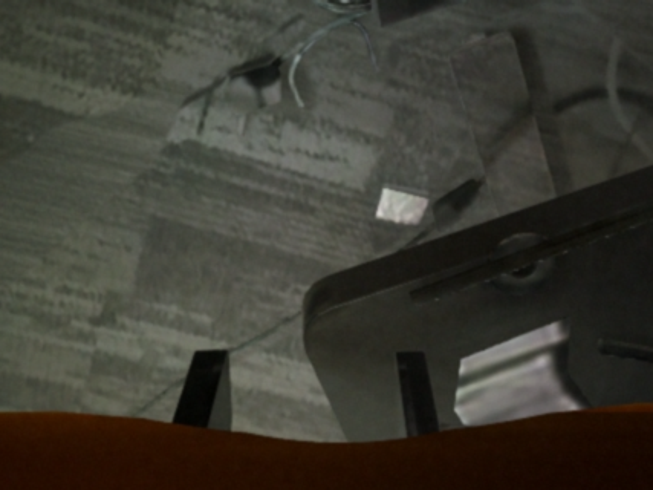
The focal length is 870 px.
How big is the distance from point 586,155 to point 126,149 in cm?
56.9

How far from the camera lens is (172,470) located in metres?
0.018

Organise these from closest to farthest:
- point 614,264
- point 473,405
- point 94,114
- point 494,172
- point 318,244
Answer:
1. point 614,264
2. point 473,405
3. point 494,172
4. point 94,114
5. point 318,244

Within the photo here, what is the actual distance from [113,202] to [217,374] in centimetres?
95.7

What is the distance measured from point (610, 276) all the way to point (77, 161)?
898 mm

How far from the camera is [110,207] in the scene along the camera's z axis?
3.633 feet

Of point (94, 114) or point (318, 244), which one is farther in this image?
point (318, 244)

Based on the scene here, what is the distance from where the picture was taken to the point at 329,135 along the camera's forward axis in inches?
41.62

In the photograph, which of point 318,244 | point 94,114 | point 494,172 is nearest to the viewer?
point 494,172

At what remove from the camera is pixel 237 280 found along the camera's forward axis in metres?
1.163

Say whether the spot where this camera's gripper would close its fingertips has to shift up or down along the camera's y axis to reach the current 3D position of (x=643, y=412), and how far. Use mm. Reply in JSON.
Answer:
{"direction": "up", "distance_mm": 28}

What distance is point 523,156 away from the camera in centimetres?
96.2

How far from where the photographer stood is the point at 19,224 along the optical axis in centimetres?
112.0

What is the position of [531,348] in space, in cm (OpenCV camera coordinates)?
(7.0, 3.5, 29.3)

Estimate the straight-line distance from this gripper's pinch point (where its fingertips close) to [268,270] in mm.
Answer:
958

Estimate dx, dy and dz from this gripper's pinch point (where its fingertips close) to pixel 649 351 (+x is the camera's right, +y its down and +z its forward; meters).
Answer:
(0.111, 0.004, 0.086)

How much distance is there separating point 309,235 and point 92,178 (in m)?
0.282

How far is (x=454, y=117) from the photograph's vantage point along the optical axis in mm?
1045

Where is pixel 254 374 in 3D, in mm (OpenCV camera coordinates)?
(-103, 185, 1243)

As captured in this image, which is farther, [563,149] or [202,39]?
[563,149]

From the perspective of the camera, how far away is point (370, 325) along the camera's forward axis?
0.947ft

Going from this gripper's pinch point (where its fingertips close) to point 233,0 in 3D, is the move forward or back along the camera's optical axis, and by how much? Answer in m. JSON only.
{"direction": "forward", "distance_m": 0.776}

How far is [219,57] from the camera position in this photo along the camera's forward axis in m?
1.008

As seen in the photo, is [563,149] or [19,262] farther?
[19,262]

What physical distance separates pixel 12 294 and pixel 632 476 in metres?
1.235

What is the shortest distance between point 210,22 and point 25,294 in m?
0.461

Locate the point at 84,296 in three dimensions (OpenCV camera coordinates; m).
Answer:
(-0.326, 0.069, 1.175)
